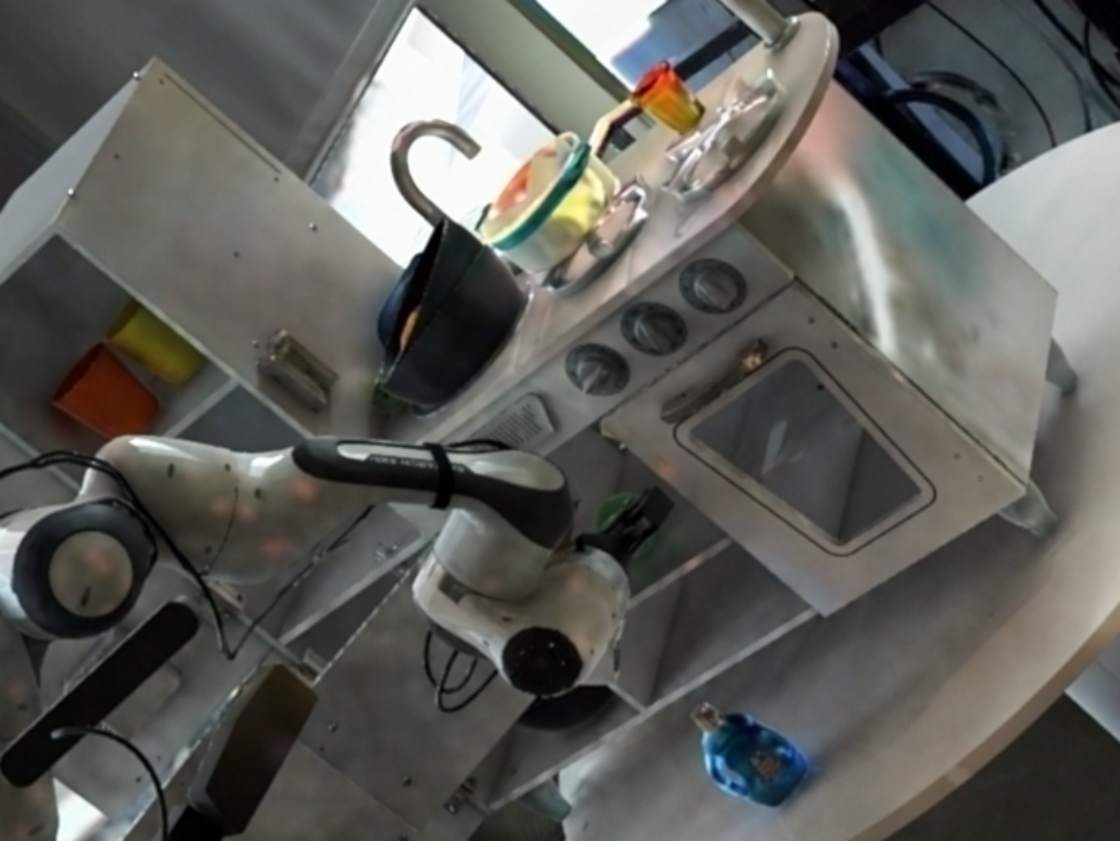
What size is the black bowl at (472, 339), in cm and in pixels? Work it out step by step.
Physical size ≈ 15.3 cm
Edge pixels: (413, 403), (510, 270)
Size in pixels = sqrt((510 - 413)^2 + (403 - 270)^2) = 165 px
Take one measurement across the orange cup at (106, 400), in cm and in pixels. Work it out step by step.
Physical size ≈ 6.9 cm
Edge pixels: (84, 423), (134, 373)
Size in pixels = sqrt((134 - 84)^2 + (423 - 373)^2) = 71 px
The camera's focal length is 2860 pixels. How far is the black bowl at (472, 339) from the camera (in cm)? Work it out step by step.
Depth = focal length * physical size / size in pixels = 2860 * 15.3 / 165 = 265.2 cm
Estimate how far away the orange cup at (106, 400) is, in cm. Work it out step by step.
Depth = focal length * physical size / size in pixels = 2860 * 6.9 / 71 = 277.9 cm
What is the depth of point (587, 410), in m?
2.58
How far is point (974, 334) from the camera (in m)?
2.60
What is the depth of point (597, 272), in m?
2.55
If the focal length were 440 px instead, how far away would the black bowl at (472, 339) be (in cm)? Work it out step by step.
Depth = focal length * physical size / size in pixels = 440 * 15.3 / 165 = 40.8 cm
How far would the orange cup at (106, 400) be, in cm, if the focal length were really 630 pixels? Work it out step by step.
Depth = focal length * physical size / size in pixels = 630 * 6.9 / 71 = 61.2 cm
